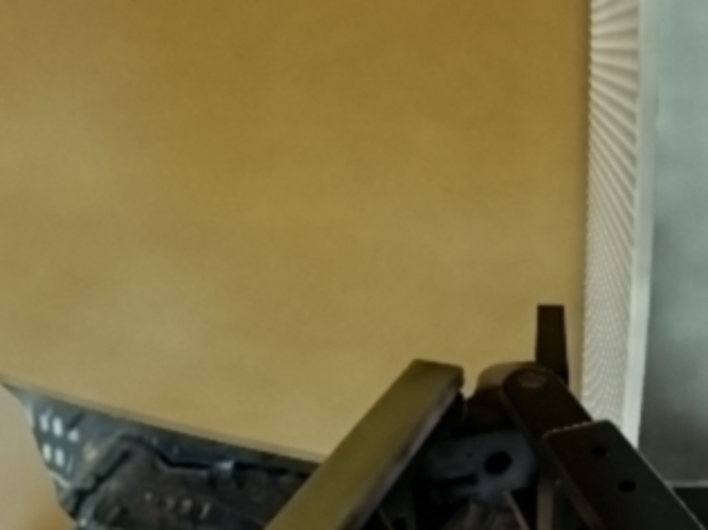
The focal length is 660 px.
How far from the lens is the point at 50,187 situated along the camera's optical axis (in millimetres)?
373

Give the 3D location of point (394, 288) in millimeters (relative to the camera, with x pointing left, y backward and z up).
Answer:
(-22, -349, -13)

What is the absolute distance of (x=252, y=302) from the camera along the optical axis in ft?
1.211

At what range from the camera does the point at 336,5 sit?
306 mm

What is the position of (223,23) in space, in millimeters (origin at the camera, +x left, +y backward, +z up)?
(71, -320, 122)

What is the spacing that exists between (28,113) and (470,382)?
0.308 meters

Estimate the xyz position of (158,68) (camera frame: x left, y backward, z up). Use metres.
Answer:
(0.108, -0.335, 0.104)

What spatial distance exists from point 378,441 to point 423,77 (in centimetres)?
24.3

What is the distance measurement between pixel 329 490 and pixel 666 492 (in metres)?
0.047

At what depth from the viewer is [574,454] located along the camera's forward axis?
88mm

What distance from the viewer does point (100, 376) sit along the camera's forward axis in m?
0.412

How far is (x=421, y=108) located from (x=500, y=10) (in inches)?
2.43

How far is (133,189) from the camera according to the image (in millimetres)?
361

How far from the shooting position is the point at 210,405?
0.400m

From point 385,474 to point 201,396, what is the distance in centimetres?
32.8

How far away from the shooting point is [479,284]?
339mm

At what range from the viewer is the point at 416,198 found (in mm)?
330

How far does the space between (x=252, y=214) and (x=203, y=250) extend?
0.038m
